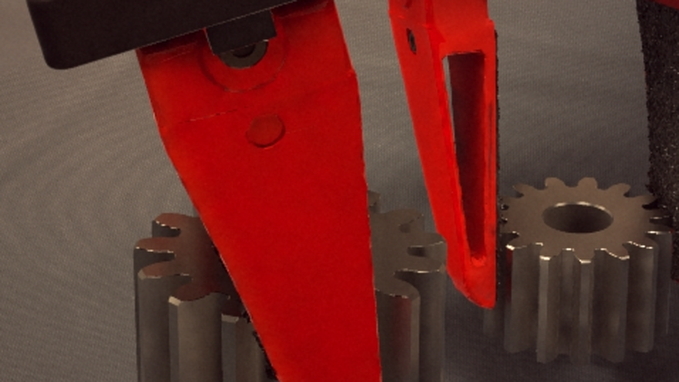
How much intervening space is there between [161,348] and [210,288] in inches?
0.62

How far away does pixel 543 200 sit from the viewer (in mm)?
616

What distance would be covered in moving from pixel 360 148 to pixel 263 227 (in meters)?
0.018

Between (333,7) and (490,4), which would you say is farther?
(490,4)

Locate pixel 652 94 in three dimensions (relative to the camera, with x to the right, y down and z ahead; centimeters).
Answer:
(6.9, -2.1, 61.3)

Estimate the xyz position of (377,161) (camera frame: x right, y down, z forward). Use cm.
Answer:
(1.0, -0.8, 73.4)

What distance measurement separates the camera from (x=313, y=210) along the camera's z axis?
1.313ft

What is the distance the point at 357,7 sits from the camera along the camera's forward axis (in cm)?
83.0

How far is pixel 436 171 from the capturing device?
1.954ft

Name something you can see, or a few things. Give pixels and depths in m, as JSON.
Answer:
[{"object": "gear", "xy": [604, 300], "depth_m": 0.599}]

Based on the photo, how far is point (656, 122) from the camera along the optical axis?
613 mm

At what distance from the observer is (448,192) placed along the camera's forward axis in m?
0.591

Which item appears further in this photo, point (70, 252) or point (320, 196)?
point (70, 252)

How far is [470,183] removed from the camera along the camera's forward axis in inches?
23.59

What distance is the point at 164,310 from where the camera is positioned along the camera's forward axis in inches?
17.27

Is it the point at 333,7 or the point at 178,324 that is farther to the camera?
the point at 178,324

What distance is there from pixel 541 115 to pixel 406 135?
0.039 meters

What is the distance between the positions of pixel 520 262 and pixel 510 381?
43 millimetres
